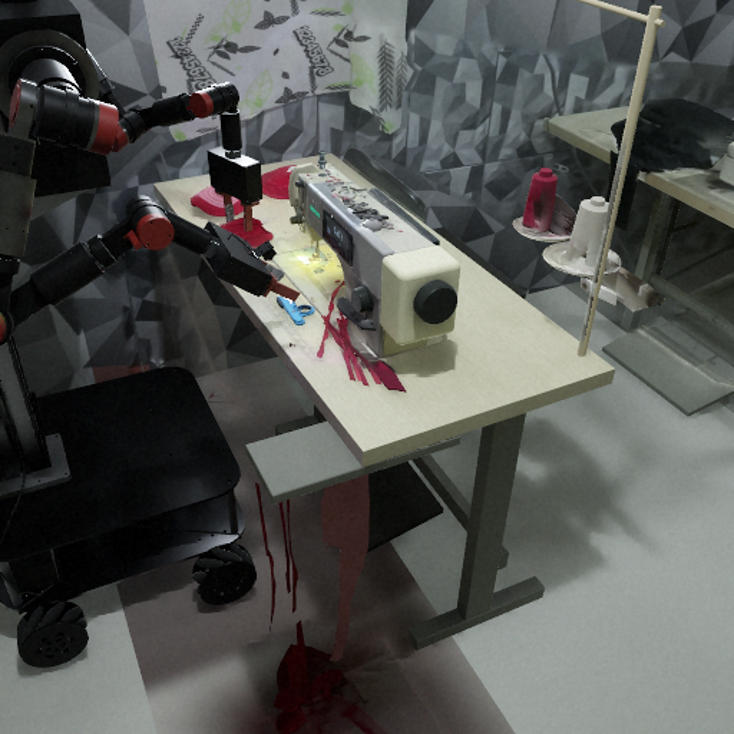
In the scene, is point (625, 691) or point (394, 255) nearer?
point (394, 255)

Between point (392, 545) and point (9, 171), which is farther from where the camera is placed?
point (392, 545)

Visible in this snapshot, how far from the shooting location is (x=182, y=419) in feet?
6.69

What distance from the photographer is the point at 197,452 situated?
6.357 ft

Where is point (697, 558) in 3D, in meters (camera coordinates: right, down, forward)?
(0.889, 0.515, 2.101)

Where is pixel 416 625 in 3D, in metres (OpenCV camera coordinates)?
(0.118, 0.618, 1.864)

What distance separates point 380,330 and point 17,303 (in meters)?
0.61

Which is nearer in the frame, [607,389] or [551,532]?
[551,532]

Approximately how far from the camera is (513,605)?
6.364ft

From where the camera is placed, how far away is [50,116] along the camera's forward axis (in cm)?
109.4

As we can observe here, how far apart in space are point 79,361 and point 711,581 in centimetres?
195.3

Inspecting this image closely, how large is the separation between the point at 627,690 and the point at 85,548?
1.32 meters

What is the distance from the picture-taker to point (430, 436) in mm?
1328

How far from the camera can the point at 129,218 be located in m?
1.19

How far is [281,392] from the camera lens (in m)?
2.65

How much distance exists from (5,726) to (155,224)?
1.21 m

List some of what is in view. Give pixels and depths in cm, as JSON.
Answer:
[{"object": "red thread cone", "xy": [536, 202], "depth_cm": 152.8}, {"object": "handwheel", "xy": [429, 303], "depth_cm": 130.9}]

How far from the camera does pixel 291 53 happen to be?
222.4 centimetres
